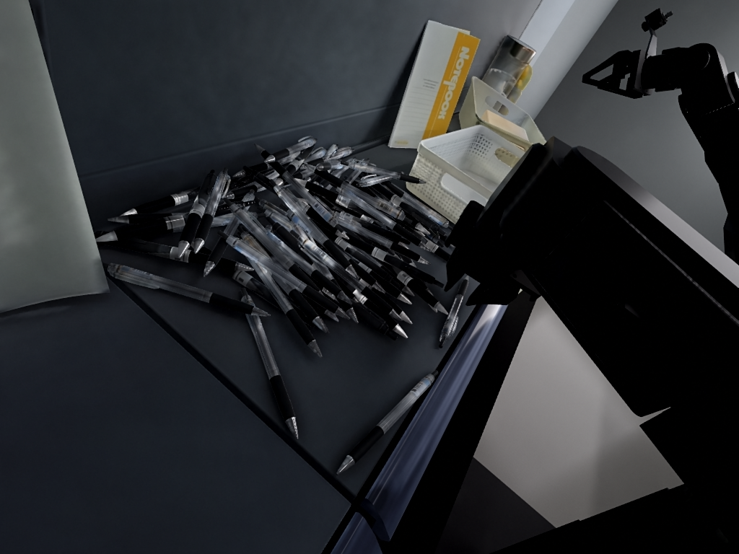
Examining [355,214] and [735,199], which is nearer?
[355,214]

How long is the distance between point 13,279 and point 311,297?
0.205 m

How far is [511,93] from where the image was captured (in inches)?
42.13

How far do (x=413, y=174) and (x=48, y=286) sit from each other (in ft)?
1.518

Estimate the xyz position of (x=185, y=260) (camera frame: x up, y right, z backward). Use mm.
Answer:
(15, -159, -344)

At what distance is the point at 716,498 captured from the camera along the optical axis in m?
0.165

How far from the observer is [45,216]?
0.236 m

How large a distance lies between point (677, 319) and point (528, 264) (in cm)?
9.3

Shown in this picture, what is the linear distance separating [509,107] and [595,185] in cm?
88.5

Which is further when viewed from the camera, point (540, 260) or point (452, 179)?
point (452, 179)

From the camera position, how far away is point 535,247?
0.865ft

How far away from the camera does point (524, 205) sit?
26.7 centimetres

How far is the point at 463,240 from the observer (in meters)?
0.372

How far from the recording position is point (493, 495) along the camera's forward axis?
4.034 ft

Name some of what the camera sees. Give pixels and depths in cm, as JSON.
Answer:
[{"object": "black pen", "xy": [425, 220], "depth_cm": 49.3}, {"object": "clear pen", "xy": [447, 325], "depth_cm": 42.4}]

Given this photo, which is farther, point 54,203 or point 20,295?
point 20,295

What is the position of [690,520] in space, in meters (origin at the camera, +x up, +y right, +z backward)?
(-0.423, 0.557, -0.689)

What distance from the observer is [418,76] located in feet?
2.133
